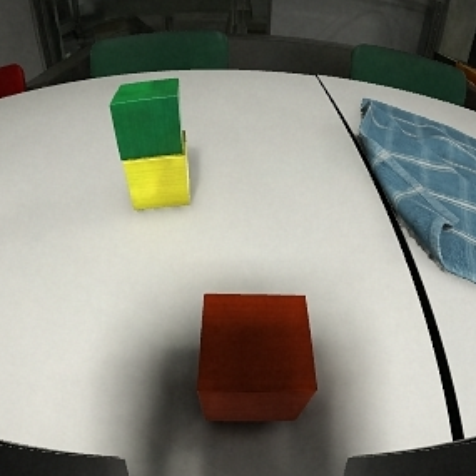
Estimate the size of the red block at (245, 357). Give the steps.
Physical span ≈ 5.0 cm
Edges: (198, 357), (313, 357)
Span in the image = 313 − 198 = 115 px
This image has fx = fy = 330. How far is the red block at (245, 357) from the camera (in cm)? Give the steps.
Depth = focal length × physical span / span in the image = 330 × 5.0 / 115 = 14.3 cm
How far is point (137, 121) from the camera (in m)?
0.214
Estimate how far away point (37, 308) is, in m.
0.211
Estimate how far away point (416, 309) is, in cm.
21.3
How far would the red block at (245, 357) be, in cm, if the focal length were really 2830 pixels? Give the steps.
Depth = focal length × physical span / span in the image = 2830 × 5.0 / 115 = 123.0 cm
